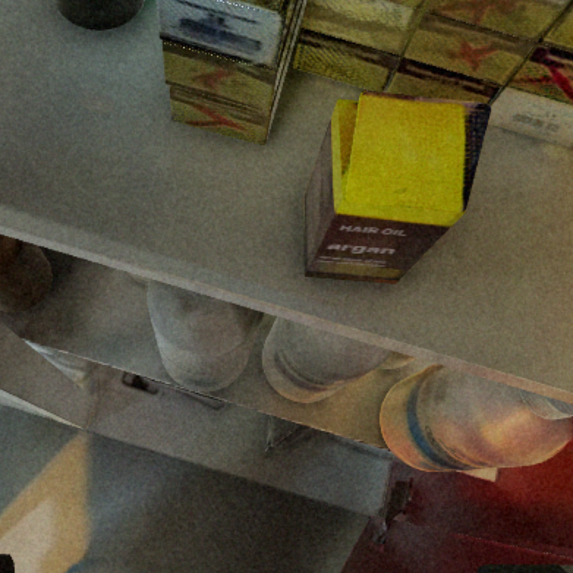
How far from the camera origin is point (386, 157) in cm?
20.2

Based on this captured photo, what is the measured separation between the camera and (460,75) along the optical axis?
293mm

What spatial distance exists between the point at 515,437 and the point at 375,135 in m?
0.297

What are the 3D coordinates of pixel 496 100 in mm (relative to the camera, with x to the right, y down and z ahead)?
(96, -86, 303)

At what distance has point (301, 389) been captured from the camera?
555mm

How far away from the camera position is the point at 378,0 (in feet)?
0.864

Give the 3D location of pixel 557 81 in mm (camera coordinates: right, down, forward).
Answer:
(115, -88, 282)

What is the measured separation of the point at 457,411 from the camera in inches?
17.96

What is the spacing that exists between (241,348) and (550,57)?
27.6 centimetres

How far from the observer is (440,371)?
0.502 metres

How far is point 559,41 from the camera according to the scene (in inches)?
10.31

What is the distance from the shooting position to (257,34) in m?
0.229

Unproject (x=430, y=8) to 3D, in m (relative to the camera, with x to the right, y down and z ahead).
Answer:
(0.057, -0.112, 0.261)

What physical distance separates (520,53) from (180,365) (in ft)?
1.109

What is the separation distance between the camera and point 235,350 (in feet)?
1.502
